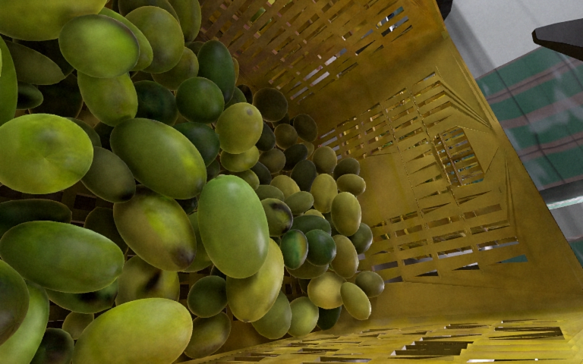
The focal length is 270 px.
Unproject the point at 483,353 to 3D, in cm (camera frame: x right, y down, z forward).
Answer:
(8.1, 7.2, 11.2)

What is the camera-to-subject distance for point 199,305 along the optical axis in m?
0.180

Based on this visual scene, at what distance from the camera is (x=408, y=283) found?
295 millimetres

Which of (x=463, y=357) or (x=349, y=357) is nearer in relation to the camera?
(x=463, y=357)

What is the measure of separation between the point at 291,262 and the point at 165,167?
0.119 m

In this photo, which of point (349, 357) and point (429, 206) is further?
point (429, 206)

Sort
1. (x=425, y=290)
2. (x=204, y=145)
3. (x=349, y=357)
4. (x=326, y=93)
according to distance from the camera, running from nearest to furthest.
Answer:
(x=349, y=357) < (x=204, y=145) < (x=425, y=290) < (x=326, y=93)

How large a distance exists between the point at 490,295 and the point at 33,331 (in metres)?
0.323

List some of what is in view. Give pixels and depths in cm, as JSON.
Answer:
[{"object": "middling green fruit", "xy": [184, 174], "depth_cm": 16.0}]

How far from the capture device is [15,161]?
9.2cm

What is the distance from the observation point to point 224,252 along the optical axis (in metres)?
0.158

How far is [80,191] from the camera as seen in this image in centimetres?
18.8

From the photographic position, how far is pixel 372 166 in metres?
0.363

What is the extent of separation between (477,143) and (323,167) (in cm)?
17.6

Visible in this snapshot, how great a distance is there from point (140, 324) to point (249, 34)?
30.5 cm

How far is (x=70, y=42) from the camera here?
11.0 cm

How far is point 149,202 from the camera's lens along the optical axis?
0.162m

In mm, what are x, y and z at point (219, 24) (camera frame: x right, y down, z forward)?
(-81, -177, 300)
